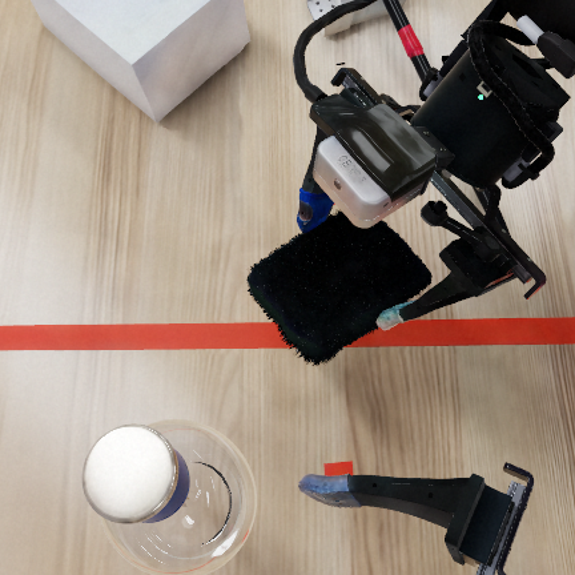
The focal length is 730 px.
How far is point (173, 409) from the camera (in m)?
0.521
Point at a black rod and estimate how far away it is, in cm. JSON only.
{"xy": [407, 31], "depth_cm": 58.9}
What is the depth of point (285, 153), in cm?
59.1
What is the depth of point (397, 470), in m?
0.496
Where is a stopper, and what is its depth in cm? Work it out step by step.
Location: (123, 478)
Edge pixels: (98, 514), (170, 442)
Size in the image = sqrt((170 - 98)**2 + (514 - 442)**2) = 102 px
Actual size ~ 4.7 cm
Distance = focal length * actual size / size in the image = 730 * 4.7 / 102 = 33.6 cm
